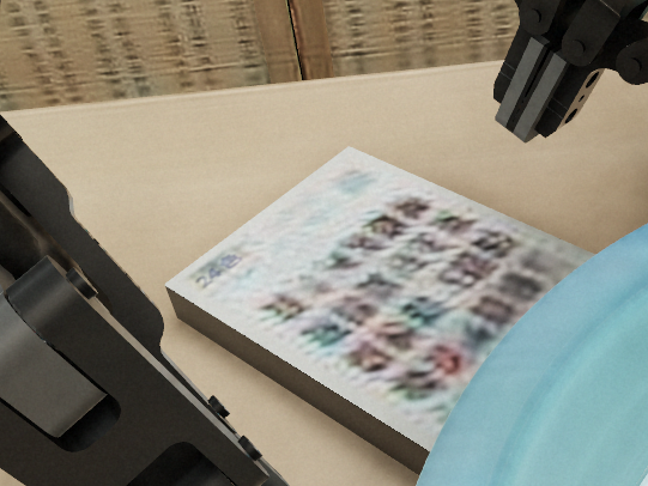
Quick one: the surface at (120,384) nearer the lens than the surface at (344,286)?
A: Yes
B: No

A: Yes

i need the depth for the surface at (107,187)
A: 41.1 cm
B: 60.6 cm

A: 41.1 cm

Along the viewing direction, how far away is the surface at (321,219)?
A: 18.0 cm
B: 34.1 cm
C: 64.7 cm
D: 122.6 cm

B: 34.1 cm

Camera-to-surface at (435,115) range?
A: 60.8 cm
B: 28.1 cm
C: 41.4 cm

C: 41.4 cm

Next, the distance between the surface at (525,202) and the surface at (120,384).
A: 113.4 cm
B: 53.5 cm
C: 25.2 cm
D: 11.9 cm

C: 25.2 cm

dist the surface at (321,219) to the surface at (107,187)?
A: 11.9 cm
B: 6.0 cm
C: 23.9 cm
D: 3.0 cm

A: 11.9 cm

Estimate the distance from the camera to the surface at (525,202).
A: 67.7 cm
B: 244.6 cm
C: 128.7 cm
D: 35.6 cm

D: 35.6 cm

Tell me the distance from the camera to the surface at (392,348).
A: 16.1 cm
B: 28.6 cm
C: 9.1 cm

B: 28.6 cm

